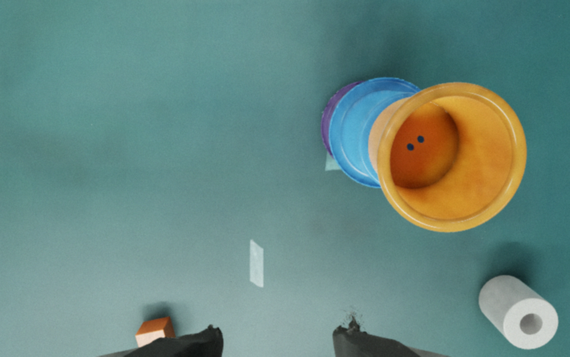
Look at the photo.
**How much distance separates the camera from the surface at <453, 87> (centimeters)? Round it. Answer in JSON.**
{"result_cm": 18}

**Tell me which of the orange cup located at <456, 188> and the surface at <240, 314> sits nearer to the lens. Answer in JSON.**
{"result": "orange cup located at <456, 188>"}

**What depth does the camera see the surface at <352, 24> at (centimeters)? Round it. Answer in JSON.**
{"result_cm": 38}

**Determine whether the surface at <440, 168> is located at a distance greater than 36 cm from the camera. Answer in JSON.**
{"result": false}

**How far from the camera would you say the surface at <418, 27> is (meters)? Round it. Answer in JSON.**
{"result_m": 0.38}

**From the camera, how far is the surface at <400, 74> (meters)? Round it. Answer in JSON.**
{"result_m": 0.38}

